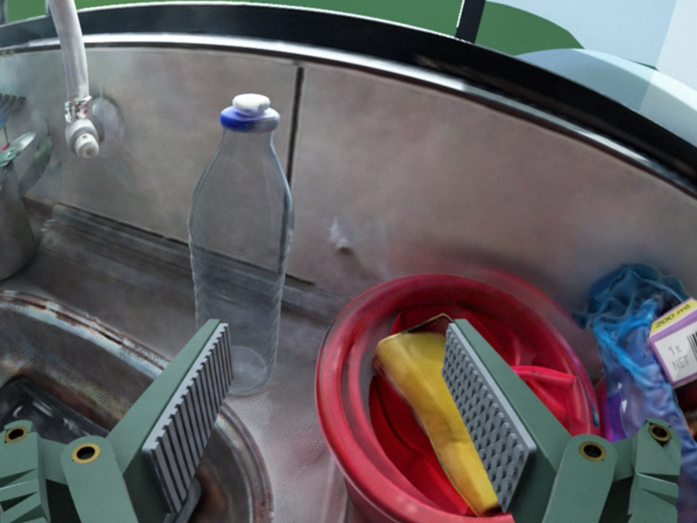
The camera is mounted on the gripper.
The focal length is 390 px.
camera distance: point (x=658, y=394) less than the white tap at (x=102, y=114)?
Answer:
yes
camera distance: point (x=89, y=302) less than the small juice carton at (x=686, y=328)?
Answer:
no
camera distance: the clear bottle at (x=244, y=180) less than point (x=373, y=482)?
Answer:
no
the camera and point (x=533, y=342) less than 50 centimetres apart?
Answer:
yes
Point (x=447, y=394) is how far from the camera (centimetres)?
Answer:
18.9 centimetres
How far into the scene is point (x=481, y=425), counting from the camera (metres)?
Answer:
0.095 metres
